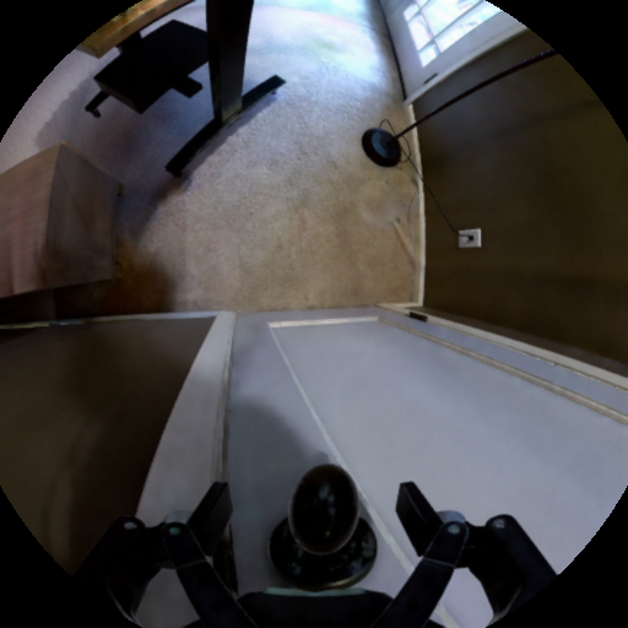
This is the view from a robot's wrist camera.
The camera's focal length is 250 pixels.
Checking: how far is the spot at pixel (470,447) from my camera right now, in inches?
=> 7.9 in.
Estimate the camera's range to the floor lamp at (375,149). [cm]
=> 92.6 cm.
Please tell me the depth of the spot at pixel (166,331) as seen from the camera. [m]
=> 0.622 m.
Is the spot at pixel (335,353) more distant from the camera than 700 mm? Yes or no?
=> No.
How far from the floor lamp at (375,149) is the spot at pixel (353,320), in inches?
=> 31.3 in.
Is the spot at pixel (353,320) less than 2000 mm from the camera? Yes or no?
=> Yes.
